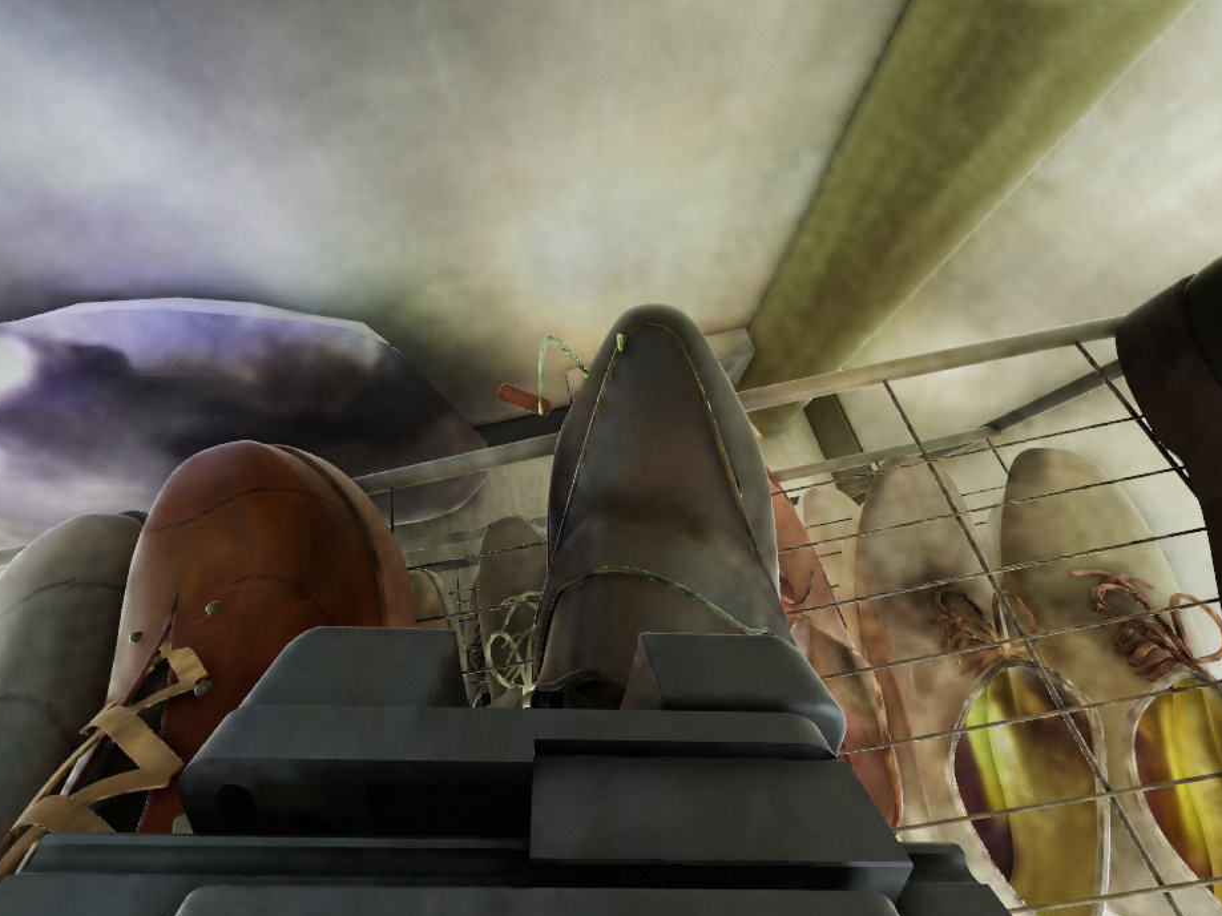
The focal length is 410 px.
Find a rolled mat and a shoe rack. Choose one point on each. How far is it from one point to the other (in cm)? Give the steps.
Rolled mat: at (1021, 60), depth ≈ 24.7 cm
Shoe rack: at (1048, 341), depth ≈ 23.4 cm
Offset in the image plane ≈ 17.1 cm
Depth offset = 24.7 - 23.4 = 1.3 cm
Total distance = sqrt(offset in the image plane^2 + depth offset^2) = sqrt(17.1^2 + 1.3^2) = 17.1 cm
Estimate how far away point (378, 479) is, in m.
0.25
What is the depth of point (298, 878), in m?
0.03
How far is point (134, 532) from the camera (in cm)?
20.9
